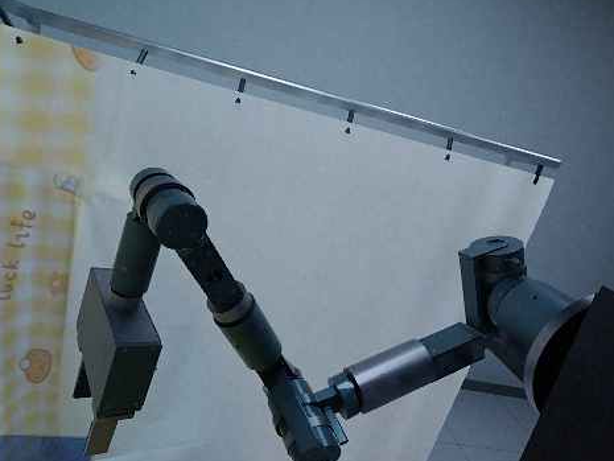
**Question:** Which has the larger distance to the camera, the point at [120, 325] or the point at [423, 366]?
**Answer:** point at [423, 366]

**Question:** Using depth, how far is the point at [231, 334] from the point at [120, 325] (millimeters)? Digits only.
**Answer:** 121

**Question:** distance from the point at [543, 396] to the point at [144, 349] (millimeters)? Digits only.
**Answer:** 414

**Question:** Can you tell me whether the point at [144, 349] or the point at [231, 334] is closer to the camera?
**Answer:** point at [144, 349]

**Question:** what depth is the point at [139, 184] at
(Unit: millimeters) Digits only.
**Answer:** 412

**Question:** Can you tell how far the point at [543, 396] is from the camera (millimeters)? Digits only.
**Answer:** 460

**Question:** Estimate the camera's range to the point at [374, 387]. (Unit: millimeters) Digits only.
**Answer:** 576

